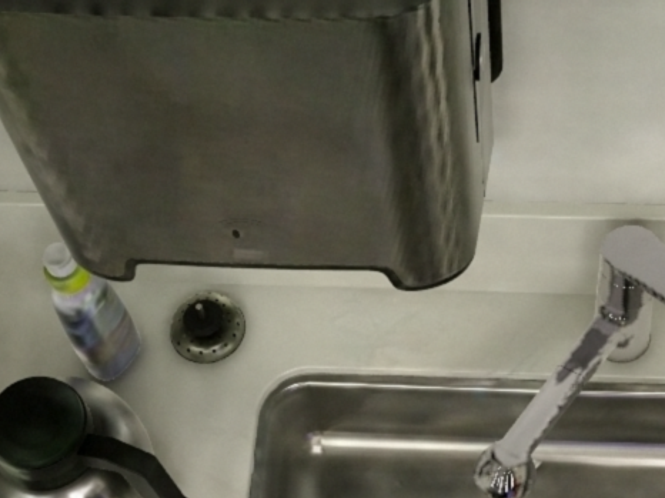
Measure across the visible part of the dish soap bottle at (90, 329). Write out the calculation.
True size ~ 6.8 cm
Edge pixels: (69, 340), (128, 311)
Size in pixels = sqrt((128 - 69)**2 + (340 - 311)**2) = 66 px
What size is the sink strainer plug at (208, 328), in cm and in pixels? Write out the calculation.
True size ~ 7.7 cm
Edge pixels: (170, 328), (245, 328)
Size in pixels = 245 - 170 = 75 px
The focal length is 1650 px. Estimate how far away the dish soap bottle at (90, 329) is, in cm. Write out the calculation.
Distance from the camera = focal length * true size / size in pixels = 1650 * 6.8 / 66 = 170.0 cm
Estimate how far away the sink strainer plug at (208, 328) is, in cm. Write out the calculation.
Distance from the camera = focal length * true size / size in pixels = 1650 * 7.7 / 75 = 169.4 cm
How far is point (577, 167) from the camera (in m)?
1.528
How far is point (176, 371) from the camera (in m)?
1.703
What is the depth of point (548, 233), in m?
1.604
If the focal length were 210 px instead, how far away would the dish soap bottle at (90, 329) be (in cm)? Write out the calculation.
Distance from the camera = focal length * true size / size in pixels = 210 * 6.8 / 66 = 21.6 cm
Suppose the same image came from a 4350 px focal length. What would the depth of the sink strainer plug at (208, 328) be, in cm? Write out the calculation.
Distance from the camera = focal length * true size / size in pixels = 4350 * 7.7 / 75 = 446.6 cm
